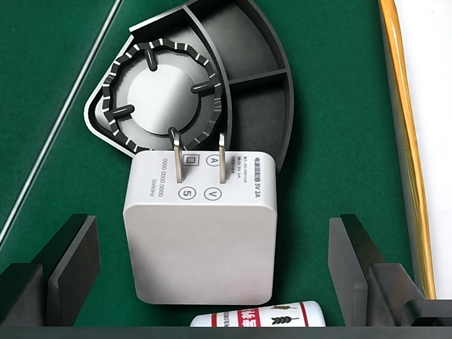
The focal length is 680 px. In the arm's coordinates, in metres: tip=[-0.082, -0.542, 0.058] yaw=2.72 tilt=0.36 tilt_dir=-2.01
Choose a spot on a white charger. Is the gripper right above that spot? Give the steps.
White charger: pixel (196, 257)
Spot straight below the gripper: (216, 239)
Error right in the image: about -0.007 m
Error up in the image: about -0.006 m
Image right, in the arm's axes = (cos(yaw), sin(yaw)) = (cos(2.72), sin(2.72)) = (-0.912, 0.409)
Image up, in the arm's axes = (-sin(yaw), cos(yaw)) = (-0.409, -0.912)
Move = error right * image right + error up * image up = -0.007 * (-0.912, 0.409) + (-0.006) * (-0.409, -0.912) = (0.009, 0.003) m
New position = tip + move = (-0.082, -0.542) + (0.009, 0.003) = (-0.073, -0.539) m
Length of the move = sqrt(0.009^2 + 0.003^2) = 0.009 m
Lined up (within 0.02 m)? 0.009 < 0.02, so yes
